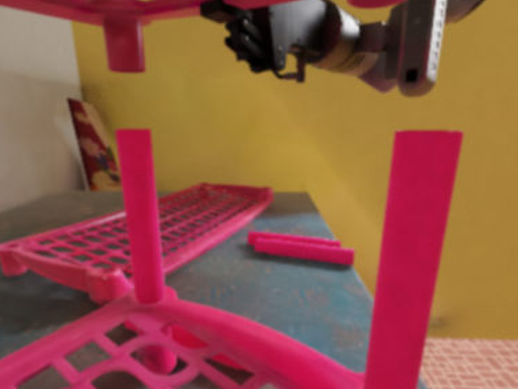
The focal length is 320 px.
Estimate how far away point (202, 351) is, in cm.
23.8
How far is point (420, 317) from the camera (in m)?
0.150
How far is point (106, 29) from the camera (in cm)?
25.1
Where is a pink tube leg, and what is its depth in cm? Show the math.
Pixel: (136, 185)
Opposite edges: (132, 128), (153, 303)
Span in the image = sqrt((153 - 132)**2 + (303 - 128)**2) = 176 px
Actual span ~ 14.5 cm
Distance = focal length * actual span / span in the image = 320 * 14.5 / 176 = 26.4 cm
